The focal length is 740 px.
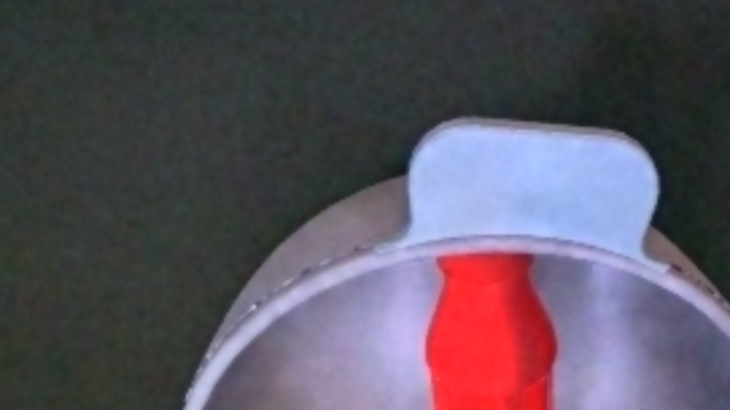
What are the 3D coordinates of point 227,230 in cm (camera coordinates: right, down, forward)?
(-3.1, 0.6, 18.3)

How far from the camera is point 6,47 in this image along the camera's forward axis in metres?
0.16

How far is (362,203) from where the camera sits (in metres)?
0.13

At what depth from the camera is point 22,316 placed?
0.20 meters

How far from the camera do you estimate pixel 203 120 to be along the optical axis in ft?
0.55

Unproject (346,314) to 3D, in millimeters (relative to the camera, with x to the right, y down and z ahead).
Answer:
(-4, 27, 187)

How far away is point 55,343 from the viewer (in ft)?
0.67

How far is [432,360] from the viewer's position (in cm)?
16.6

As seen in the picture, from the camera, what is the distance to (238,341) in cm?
12.6

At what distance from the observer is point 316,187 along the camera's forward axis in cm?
17.5

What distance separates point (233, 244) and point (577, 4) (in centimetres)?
9.8

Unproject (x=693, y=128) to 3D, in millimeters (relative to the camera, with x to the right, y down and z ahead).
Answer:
(77, -18, 161)

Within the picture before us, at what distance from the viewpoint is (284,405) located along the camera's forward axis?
18.4 centimetres
